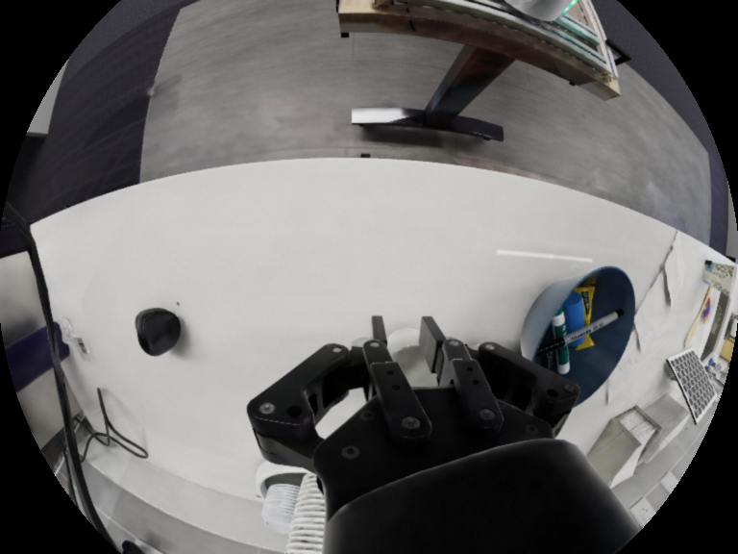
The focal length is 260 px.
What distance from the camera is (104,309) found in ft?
0.79

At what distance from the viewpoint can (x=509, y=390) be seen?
0.10 meters

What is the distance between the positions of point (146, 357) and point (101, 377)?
0.22 meters

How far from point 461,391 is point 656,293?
51.8cm

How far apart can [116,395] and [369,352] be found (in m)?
0.56

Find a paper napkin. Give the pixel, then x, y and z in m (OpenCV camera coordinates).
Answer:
(654, 318), at (0.538, 0.079, 0.258)

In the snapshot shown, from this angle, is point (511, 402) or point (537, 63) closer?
point (511, 402)

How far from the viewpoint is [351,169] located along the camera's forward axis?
21.3cm

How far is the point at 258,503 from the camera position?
1.134 feet

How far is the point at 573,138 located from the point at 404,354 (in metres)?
1.54

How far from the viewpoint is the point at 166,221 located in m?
0.22

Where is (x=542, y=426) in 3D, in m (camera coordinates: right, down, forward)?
(0.061, 0.053, 0.065)

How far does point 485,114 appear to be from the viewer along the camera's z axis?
0.94m

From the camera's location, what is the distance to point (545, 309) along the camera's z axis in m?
0.20

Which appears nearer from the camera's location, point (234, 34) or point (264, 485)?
point (264, 485)

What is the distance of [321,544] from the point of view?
167 mm

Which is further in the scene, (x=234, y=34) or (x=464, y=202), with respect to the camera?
(x=234, y=34)

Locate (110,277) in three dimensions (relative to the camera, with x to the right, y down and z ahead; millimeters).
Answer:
(-365, 1, 231)

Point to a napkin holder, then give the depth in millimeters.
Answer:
(600,450), 317 millimeters
